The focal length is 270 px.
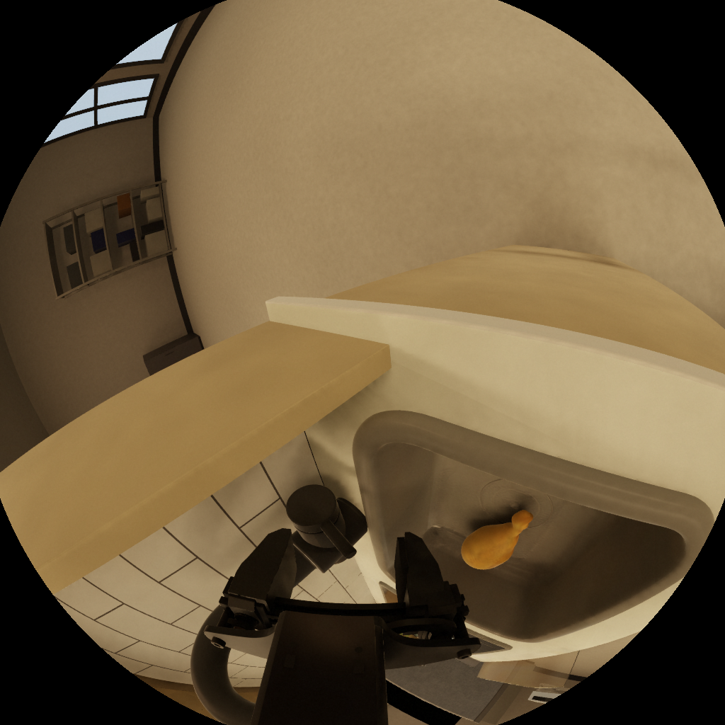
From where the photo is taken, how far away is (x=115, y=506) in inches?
1.29

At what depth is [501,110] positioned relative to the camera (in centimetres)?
39.1

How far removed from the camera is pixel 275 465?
15.5 cm

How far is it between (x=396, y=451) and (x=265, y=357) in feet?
0.279

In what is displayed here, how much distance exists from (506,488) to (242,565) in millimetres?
172

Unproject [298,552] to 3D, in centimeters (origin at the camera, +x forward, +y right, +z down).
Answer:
(14.4, -4.3, 12.8)

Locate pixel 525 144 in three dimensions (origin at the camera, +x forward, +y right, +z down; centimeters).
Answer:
(41.1, 40.1, -53.5)

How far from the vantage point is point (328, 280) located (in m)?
1.088

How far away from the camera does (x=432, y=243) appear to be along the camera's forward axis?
72.4cm

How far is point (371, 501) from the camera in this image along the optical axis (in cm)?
14.1

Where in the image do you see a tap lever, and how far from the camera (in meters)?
(304,510), 0.141 meters

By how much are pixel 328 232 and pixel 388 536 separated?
1.043 meters

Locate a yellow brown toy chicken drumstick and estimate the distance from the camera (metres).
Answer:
(483, 553), 0.157 metres

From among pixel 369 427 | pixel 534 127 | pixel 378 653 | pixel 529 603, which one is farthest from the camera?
pixel 534 127

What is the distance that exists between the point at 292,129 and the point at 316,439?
4.211 feet

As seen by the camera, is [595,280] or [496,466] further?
[595,280]

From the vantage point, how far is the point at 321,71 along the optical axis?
587 mm

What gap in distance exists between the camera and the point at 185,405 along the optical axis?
6.8 centimetres

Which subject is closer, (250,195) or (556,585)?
(556,585)
